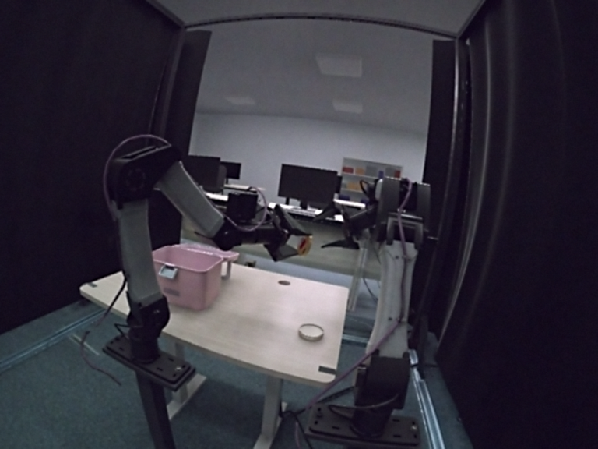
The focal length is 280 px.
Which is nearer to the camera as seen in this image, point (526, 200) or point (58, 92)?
point (526, 200)

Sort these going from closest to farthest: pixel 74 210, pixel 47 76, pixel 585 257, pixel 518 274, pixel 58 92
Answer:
1. pixel 585 257
2. pixel 518 274
3. pixel 47 76
4. pixel 58 92
5. pixel 74 210

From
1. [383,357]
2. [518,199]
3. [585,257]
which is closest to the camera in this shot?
[383,357]

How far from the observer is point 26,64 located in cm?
73.8

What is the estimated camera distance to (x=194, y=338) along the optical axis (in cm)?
60.4

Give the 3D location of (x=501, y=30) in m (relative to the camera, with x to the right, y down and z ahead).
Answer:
(0.981, -0.940, 0.871)

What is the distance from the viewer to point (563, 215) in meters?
0.558

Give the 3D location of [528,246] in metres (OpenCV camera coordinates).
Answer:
(0.771, 0.075, 0.717)

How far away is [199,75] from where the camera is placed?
1926mm

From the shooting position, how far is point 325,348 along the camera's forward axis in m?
0.656

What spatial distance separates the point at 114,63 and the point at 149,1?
19.61 inches

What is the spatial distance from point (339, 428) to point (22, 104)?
1797 millimetres

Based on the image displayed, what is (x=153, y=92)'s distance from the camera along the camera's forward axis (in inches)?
69.18

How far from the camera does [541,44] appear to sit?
0.597m

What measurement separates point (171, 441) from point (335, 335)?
560 mm

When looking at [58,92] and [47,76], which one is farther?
[58,92]

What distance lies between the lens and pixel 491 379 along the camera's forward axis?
700 mm

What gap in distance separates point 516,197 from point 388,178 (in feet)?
2.309

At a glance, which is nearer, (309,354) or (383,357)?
(383,357)

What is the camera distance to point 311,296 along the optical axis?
971 millimetres

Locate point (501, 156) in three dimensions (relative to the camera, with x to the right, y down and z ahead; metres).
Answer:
(0.879, -0.296, 0.970)

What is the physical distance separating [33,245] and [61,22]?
1277 millimetres

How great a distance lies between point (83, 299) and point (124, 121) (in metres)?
1.339
